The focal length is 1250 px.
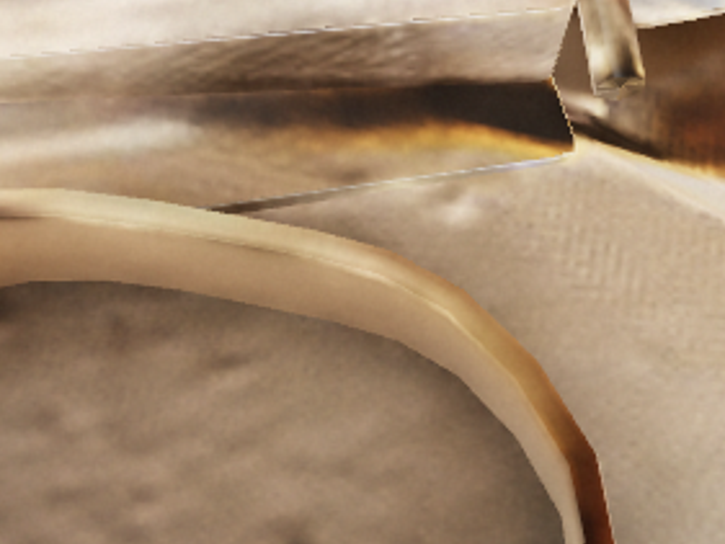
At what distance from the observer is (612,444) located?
0.180 m

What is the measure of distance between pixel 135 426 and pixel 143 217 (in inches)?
1.44

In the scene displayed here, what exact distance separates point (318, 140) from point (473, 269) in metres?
0.033

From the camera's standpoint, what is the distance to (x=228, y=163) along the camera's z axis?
0.658ft

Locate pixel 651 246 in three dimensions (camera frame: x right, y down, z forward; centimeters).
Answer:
(4.5, -0.4, 19.2)

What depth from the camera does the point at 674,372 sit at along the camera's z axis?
0.601 feet

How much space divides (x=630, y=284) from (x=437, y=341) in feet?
0.117

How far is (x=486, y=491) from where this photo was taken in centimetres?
17.9

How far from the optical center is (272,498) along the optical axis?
0.182 metres

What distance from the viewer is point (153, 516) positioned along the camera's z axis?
7.21 inches

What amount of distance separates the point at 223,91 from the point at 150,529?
6.8cm

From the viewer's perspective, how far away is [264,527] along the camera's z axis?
18.1 centimetres

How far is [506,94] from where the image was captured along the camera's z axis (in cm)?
20.1

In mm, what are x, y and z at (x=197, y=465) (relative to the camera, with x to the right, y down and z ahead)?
(-23, 28, 186)

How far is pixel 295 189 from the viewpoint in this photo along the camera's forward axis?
19.9cm

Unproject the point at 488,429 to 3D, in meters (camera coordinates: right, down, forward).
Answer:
(0.019, 0.023, 0.183)
